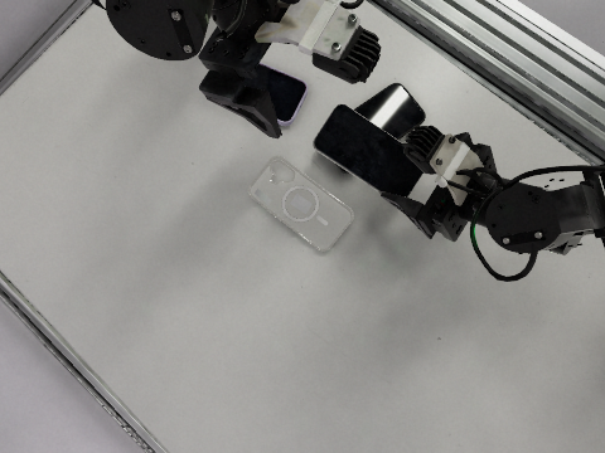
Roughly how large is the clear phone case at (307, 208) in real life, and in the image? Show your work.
True size ≈ 15.4 cm
Edge pixels: (260, 171), (341, 235)
Size in pixels = √((341 - 260)² + (235 - 171)²) = 103 px
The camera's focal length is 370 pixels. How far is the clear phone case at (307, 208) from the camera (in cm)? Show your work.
Depth = focal length × true size / size in pixels = 370 × 15.4 / 103 = 55.3 cm
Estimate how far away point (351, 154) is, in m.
0.489
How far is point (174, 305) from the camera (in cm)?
54.1
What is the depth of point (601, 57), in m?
0.537
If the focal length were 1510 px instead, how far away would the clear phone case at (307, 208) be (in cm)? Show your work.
Depth = focal length × true size / size in pixels = 1510 × 15.4 / 103 = 225.8 cm
